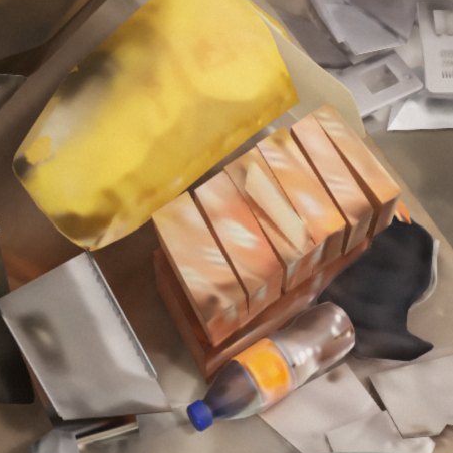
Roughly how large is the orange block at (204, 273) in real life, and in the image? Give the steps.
Physical size ≈ 13.1 cm
Opposite edges: (168, 203), (234, 330)
Size in pixels = √((234 − 168)² + (330 − 203)²) = 143 px
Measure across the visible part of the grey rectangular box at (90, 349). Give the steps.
Physical size ≈ 9.3 cm
Opposite edges: (38, 379), (132, 327)
Size in pixels = √((132 − 38)² + (379 − 327)²) = 107 px
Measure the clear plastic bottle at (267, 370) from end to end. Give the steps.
Physical size ≈ 16.0 cm
Opposite edges: (208, 410), (348, 317)
Size in pixels = √((348 − 208)² + (410 − 317)²) = 168 px
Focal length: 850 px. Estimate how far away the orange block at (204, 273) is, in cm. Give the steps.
Distance = focal length × physical size ÷ size in pixels = 850 × 13.1 ÷ 143 = 77.9 cm
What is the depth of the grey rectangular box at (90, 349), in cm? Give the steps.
Distance = focal length × physical size ÷ size in pixels = 850 × 9.3 ÷ 107 = 73.9 cm
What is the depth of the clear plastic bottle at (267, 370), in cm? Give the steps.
Distance = focal length × physical size ÷ size in pixels = 850 × 16.0 ÷ 168 = 81.0 cm
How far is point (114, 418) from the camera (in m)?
0.777
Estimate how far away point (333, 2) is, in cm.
213.2
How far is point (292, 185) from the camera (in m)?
0.774
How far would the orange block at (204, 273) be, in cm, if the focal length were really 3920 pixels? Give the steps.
Distance = focal length × physical size ÷ size in pixels = 3920 × 13.1 ÷ 143 = 359.1 cm
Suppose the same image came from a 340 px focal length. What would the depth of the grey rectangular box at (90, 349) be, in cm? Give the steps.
Distance = focal length × physical size ÷ size in pixels = 340 × 9.3 ÷ 107 = 29.6 cm
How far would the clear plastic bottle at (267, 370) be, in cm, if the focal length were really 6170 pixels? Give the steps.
Distance = focal length × physical size ÷ size in pixels = 6170 × 16.0 ÷ 168 = 587.6 cm
